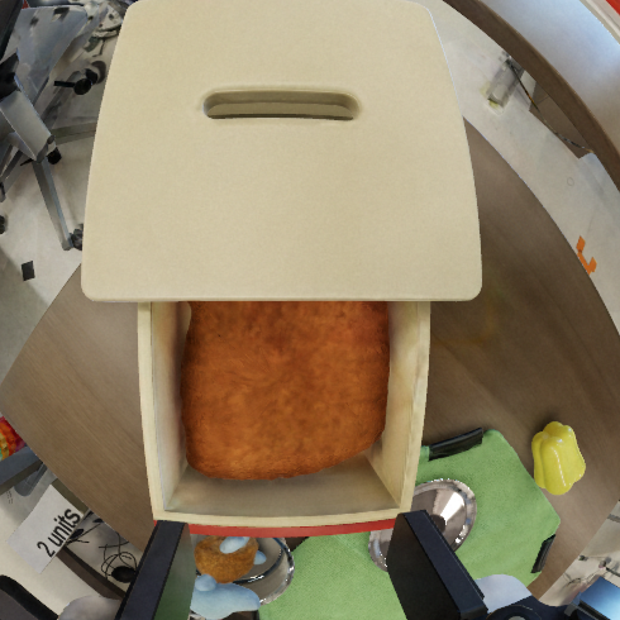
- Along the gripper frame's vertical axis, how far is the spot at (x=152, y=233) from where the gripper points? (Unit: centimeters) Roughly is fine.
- It's 9 centimeters up.
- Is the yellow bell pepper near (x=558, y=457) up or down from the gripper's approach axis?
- Move down.
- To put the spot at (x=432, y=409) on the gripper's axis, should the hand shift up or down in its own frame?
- Move the gripper down.
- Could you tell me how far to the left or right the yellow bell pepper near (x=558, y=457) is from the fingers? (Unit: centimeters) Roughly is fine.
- Maybe 23 centimeters to the right.
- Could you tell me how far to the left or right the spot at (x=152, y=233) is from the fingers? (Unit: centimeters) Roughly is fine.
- Maybe 5 centimeters to the left.
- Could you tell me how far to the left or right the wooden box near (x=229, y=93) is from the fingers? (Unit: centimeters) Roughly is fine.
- Maybe 2 centimeters to the left.
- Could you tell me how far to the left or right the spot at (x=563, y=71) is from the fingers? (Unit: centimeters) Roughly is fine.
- Maybe 14 centimeters to the right.
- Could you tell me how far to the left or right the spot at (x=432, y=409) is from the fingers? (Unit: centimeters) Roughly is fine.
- Maybe 11 centimeters to the right.
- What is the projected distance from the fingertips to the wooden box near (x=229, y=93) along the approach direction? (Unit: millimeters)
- Still 46 millimeters.
